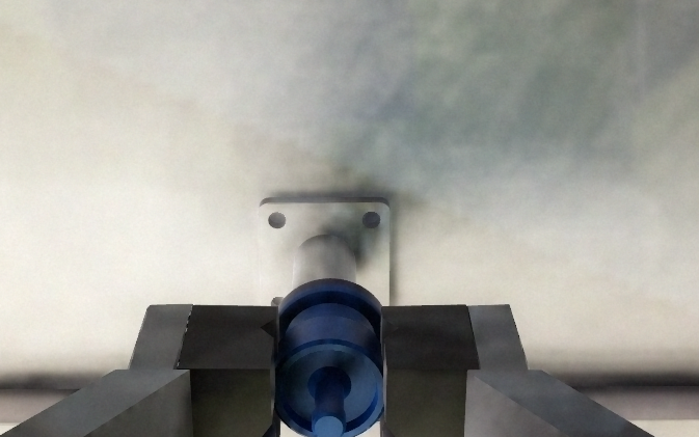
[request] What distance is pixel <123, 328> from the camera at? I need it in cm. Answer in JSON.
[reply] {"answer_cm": 16.5}
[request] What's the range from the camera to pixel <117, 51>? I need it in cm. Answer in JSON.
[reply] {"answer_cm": 15.0}
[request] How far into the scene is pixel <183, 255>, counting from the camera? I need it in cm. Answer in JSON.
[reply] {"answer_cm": 16.1}
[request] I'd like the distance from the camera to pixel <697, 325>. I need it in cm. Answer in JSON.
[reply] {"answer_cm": 16.6}
